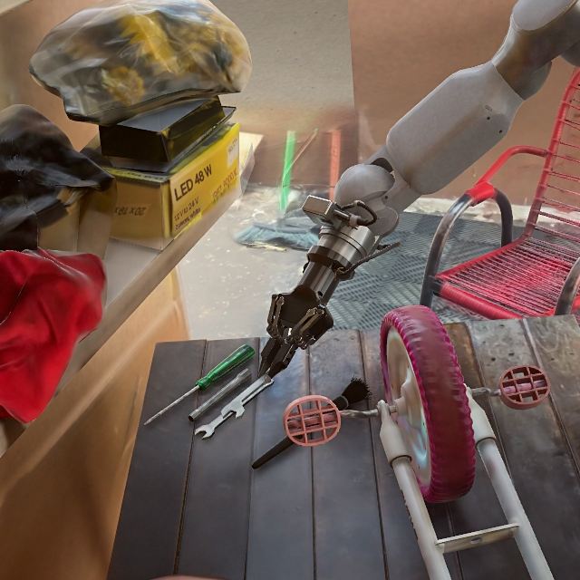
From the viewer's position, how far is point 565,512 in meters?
1.069

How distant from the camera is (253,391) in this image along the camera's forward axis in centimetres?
121.8

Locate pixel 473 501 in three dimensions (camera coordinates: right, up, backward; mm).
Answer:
(214, -246, -1097)

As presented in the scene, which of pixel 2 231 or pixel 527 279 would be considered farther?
pixel 527 279

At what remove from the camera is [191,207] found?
1.080m

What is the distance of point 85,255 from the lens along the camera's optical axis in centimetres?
97.8

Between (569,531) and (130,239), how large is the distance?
58.6cm

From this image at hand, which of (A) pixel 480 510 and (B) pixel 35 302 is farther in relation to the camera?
(A) pixel 480 510

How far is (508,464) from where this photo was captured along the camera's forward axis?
1.144m

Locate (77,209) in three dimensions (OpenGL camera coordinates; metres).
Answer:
(-0.230, 0.087, -1.020)

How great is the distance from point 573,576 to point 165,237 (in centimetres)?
56.5

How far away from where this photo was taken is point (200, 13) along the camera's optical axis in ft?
3.518

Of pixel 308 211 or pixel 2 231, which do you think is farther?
pixel 308 211

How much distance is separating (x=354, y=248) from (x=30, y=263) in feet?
1.763

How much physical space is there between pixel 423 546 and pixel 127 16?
2.118 ft

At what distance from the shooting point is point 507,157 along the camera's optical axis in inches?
102.00

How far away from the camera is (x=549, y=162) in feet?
8.472
